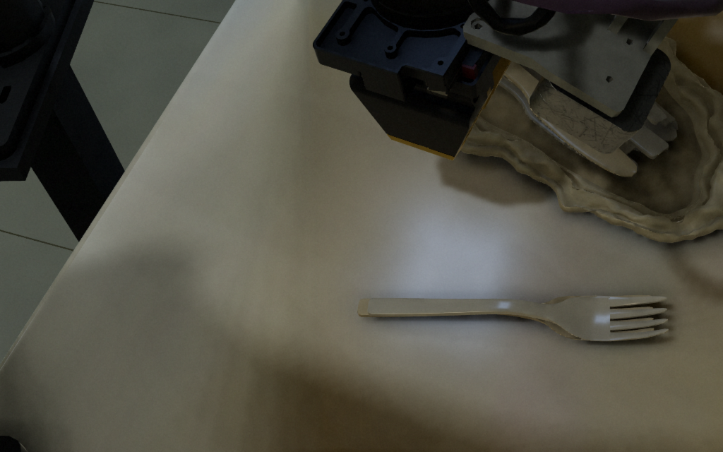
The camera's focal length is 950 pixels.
The depth of the utensil at pixel x=640, y=140 is 49.2 cm.
Along the camera's viewing axis, point x=680, y=186 is 48.2 cm out.
From the viewpoint of this photo, the fork at pixel x=590, y=312 is 44.3 cm away.
Going straight from the utensil at pixel x=640, y=140 to the fork at pixel x=590, y=312 covers 10.5 cm.
Of point x=340, y=298 and point x=123, y=6, the one sitting further away is point x=123, y=6.
The z-distance from the camera to point x=310, y=236 is 49.8 cm.
Of point x=493, y=183 and point x=11, y=313, the one farther from the camera is point x=11, y=313.
Point x=126, y=197 lies at roughly 53.1 cm from the camera.
